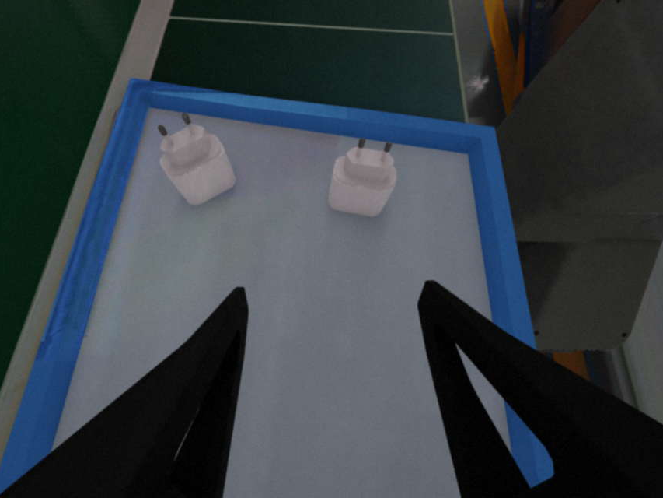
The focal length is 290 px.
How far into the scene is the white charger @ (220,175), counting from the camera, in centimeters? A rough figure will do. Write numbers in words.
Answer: twenty-four centimetres
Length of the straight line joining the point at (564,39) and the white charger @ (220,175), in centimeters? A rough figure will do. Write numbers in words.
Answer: one hundred thirty-four centimetres
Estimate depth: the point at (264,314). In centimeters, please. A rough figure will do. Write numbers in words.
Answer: twenty-three centimetres
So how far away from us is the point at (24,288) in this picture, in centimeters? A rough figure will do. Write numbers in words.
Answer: twenty-three centimetres
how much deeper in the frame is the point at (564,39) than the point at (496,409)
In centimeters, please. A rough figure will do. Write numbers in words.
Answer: eighty-two centimetres
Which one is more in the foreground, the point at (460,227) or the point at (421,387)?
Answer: the point at (421,387)
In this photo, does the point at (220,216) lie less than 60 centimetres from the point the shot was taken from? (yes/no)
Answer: yes
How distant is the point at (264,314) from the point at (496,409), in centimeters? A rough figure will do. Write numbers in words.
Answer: nineteen centimetres
